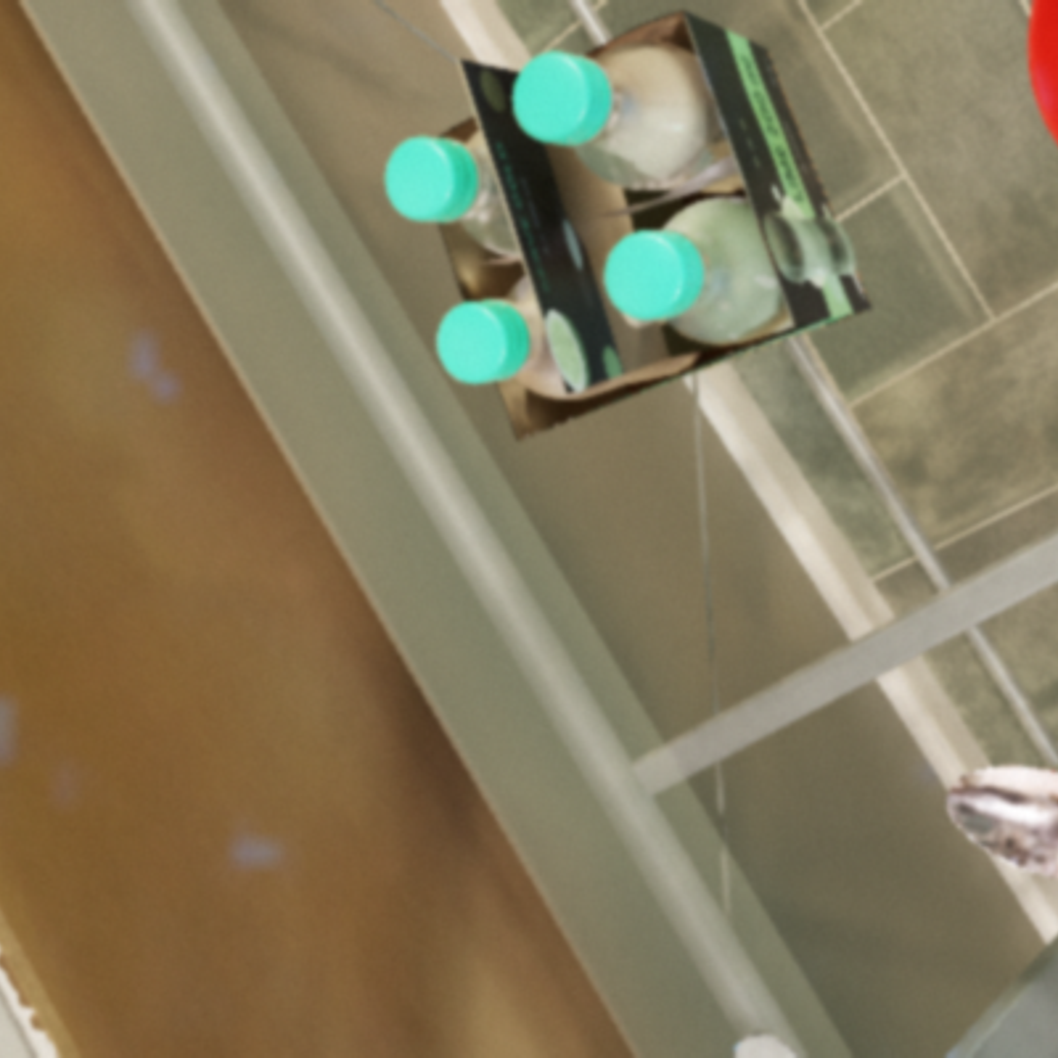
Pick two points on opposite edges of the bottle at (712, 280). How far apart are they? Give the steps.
Physical size ≈ 4.7 cm
Edge pixels: (688, 206), (734, 343)
Size in pixels = sqrt((734 - 688)^2 + (343 - 206)^2) = 145 px
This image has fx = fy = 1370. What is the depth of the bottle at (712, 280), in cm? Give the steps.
Distance from the camera = focal length * physical size / size in pixels = 1370 * 4.7 / 145 = 44.4 cm
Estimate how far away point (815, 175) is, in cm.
53.1
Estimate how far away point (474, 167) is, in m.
0.436
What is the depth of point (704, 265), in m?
0.408
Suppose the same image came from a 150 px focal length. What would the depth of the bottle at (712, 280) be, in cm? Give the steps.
Distance from the camera = focal length * physical size / size in pixels = 150 * 4.7 / 145 = 4.9 cm
